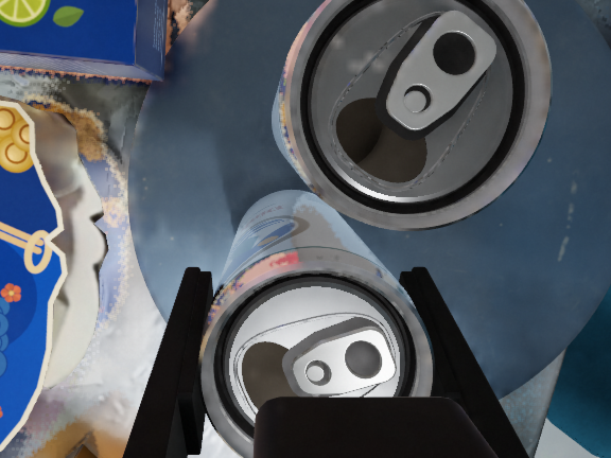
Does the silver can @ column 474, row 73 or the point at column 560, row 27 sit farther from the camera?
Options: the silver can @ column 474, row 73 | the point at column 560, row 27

the point at column 560, row 27

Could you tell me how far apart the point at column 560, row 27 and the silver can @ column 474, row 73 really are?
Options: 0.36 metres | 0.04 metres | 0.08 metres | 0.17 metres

0.17 metres

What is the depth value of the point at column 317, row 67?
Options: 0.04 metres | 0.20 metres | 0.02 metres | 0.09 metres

0.09 metres

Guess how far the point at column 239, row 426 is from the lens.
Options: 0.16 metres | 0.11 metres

0.11 metres

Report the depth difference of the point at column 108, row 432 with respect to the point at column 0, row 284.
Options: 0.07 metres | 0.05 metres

0.07 metres

